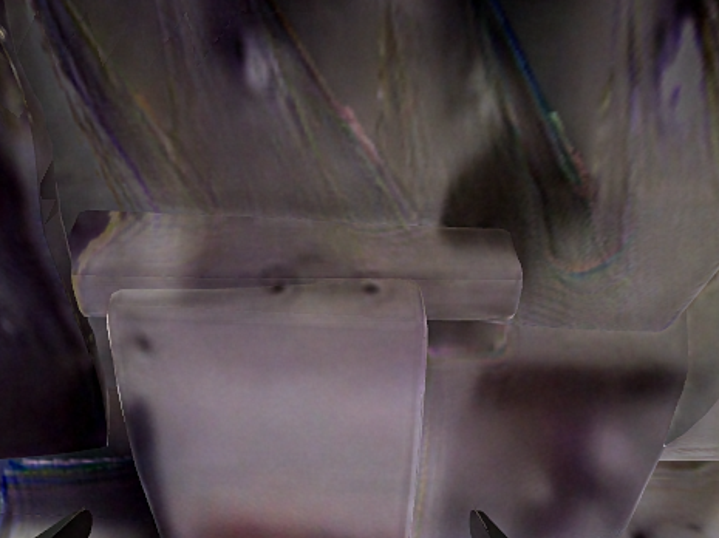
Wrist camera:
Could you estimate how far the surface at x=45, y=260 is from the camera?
roughly 6.5 cm
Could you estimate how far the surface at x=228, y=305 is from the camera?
roughly 7.1 cm
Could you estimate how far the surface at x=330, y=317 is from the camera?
roughly 7.1 cm
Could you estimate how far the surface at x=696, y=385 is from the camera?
roughly 10.2 cm
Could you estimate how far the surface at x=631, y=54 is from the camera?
roughly 7.1 cm
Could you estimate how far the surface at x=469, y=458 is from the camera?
roughly 10.9 cm
